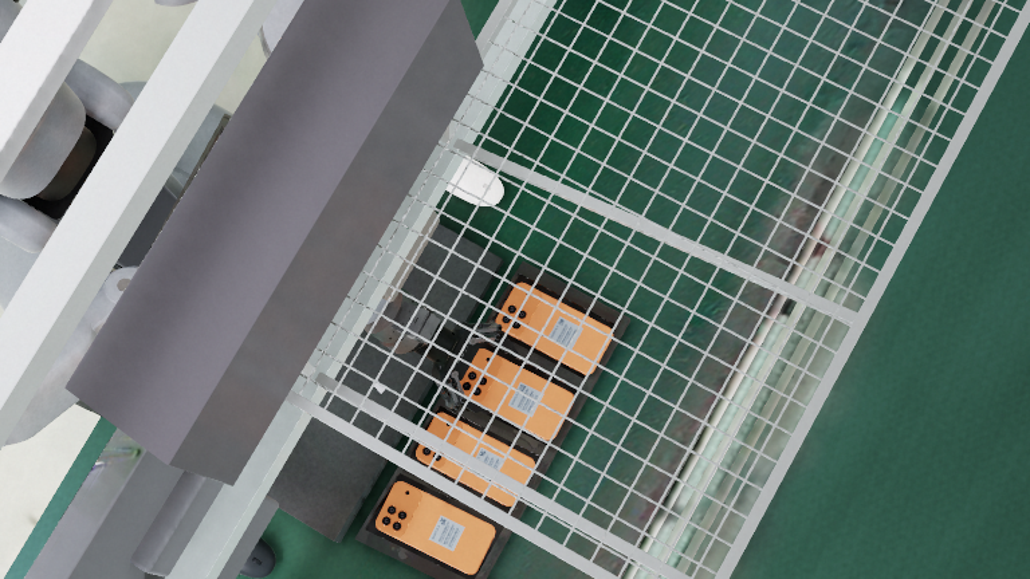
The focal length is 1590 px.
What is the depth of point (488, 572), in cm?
225.3
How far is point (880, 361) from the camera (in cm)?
226.6
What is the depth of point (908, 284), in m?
2.285
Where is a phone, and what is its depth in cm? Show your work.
Pixel: (431, 523)
Edge pixels: (385, 502), (486, 553)
Apparent span = √((486 - 385)² + (553 - 502)²) = 113 px
Real span ≈ 16.2 cm
Distance = focal length · real span / apparent span = 1590 · 16.2 / 113 = 227.9 cm
